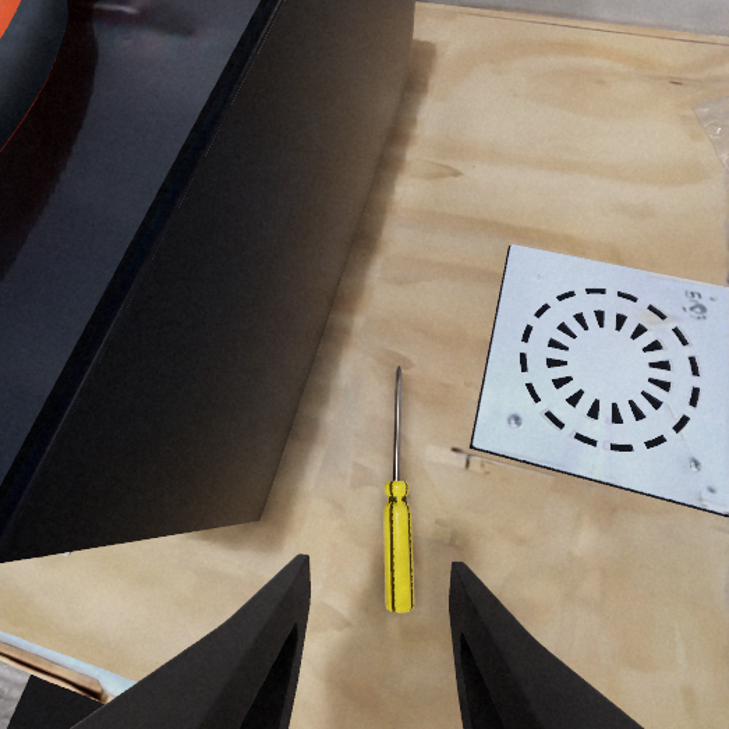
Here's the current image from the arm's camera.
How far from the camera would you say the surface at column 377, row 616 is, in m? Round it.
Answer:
0.22m.
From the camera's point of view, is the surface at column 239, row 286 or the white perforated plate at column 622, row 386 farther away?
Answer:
The white perforated plate at column 622, row 386.
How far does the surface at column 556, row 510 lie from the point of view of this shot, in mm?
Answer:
236mm.
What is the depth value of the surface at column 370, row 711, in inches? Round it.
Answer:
8in.
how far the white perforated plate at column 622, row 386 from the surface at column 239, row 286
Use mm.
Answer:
244mm.
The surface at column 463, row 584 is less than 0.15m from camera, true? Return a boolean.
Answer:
True
